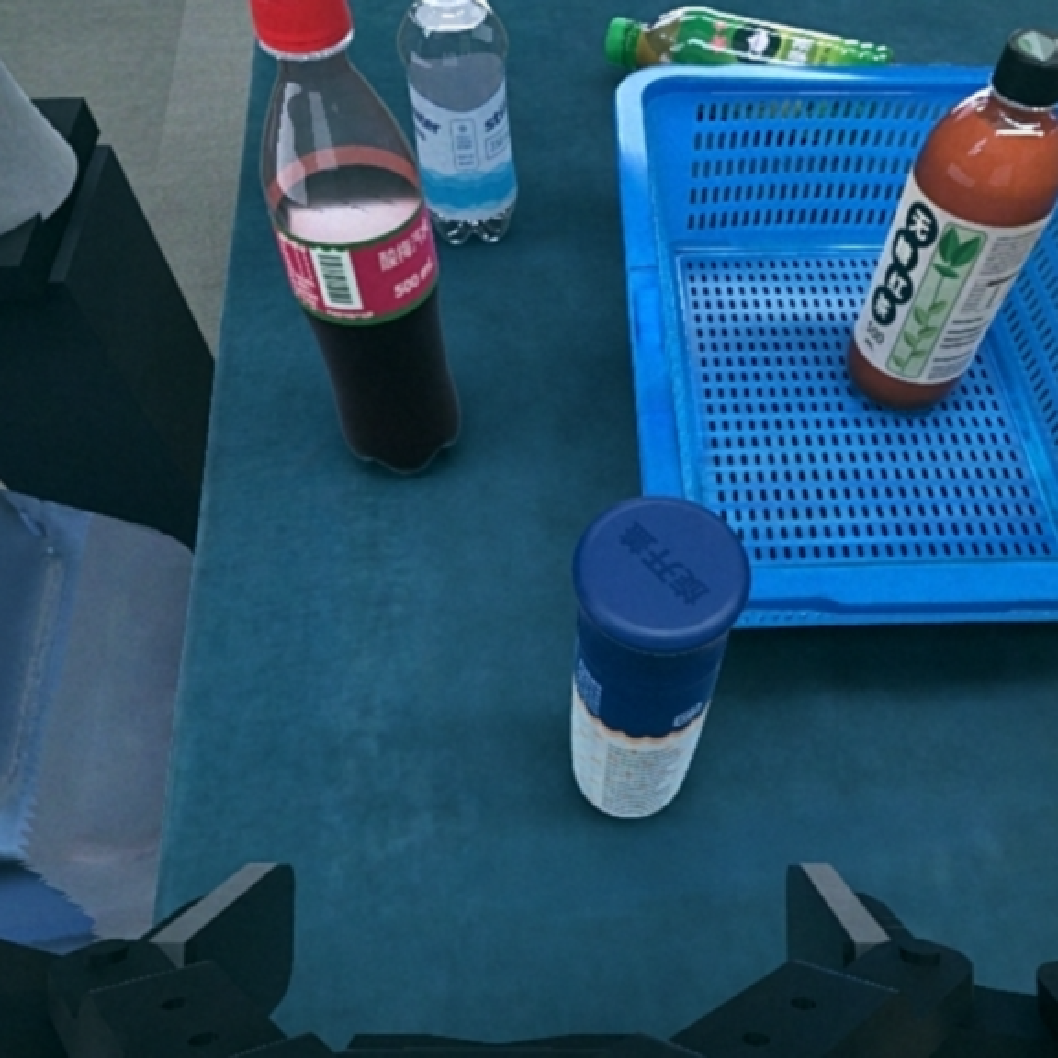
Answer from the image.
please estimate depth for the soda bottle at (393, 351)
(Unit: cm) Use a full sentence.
The soda bottle at (393, 351) appears at a camera distance of 39.6 cm.
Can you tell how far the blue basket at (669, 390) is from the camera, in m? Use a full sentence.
The blue basket at (669, 390) is at a depth of 0.377 m.
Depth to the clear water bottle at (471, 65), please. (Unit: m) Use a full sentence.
Looking through the camera, the clear water bottle at (471, 65) is about 0.472 m away.
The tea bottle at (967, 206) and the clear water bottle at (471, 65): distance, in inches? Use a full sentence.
Between the tea bottle at (967, 206) and the clear water bottle at (471, 65), the distance is 10.5 in.
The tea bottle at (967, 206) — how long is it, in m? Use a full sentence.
From one end to the other, the tea bottle at (967, 206) is roughly 0.166 m.
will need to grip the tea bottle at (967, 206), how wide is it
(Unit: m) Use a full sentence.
The physical width of the tea bottle at (967, 206) comes out to 0.064 m.
